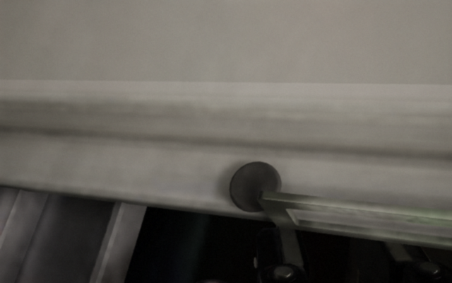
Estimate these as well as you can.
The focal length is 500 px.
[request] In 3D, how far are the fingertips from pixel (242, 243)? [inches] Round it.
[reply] 5in.
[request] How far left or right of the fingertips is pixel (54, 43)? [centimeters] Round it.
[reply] Left: 9cm.
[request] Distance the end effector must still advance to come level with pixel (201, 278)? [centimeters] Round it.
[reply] 6cm.
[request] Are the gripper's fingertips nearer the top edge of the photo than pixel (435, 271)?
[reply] Yes.
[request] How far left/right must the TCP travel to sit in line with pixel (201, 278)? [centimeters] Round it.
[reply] Left: 5cm.
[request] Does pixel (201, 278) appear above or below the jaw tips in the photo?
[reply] Below.
